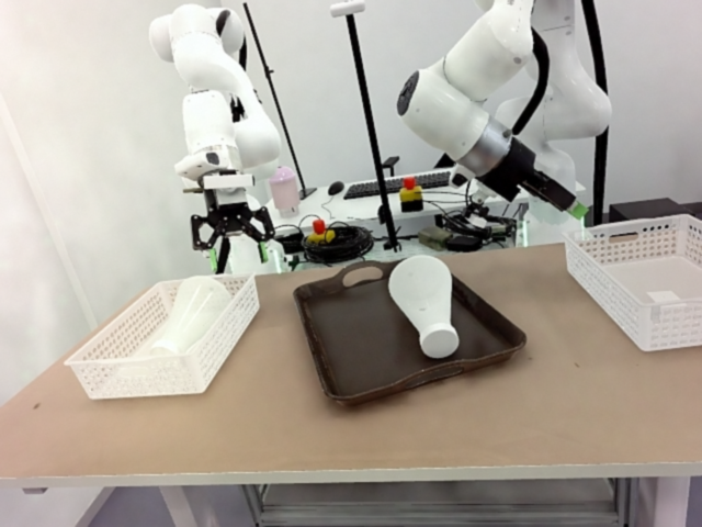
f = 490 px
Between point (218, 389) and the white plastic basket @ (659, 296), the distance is 0.68 meters.
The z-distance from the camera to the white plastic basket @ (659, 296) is 0.74 meters.
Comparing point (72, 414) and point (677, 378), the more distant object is point (72, 414).
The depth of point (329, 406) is 0.64 meters.
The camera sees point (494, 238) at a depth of 1.30 meters.
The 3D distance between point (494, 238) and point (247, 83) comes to 0.73 meters.
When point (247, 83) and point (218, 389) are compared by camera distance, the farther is point (247, 83).
